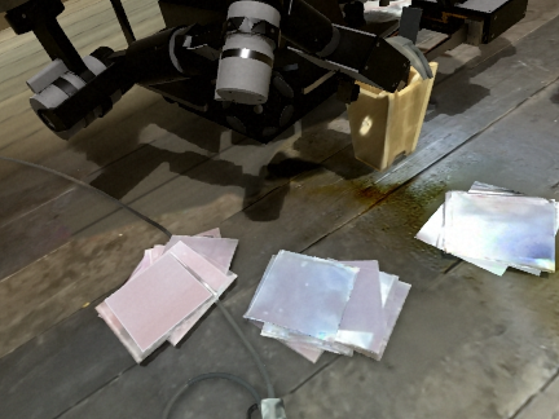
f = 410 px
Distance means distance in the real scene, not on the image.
As the crow flies, pixel (x=263, y=312) to pixel (x=290, y=114) is 40.1 cm.
For pixel (x=290, y=114) versus pixel (x=127, y=309), closer to the camera is pixel (x=127, y=309).
Of pixel (x=240, y=113) and pixel (x=325, y=301), the shallower in depth is pixel (x=325, y=301).
Taking depth into account, pixel (x=325, y=301) and pixel (x=127, y=309) are 27.7 cm apart.
Pixel (x=263, y=312) appears at a camera distance of 53.6 cm.
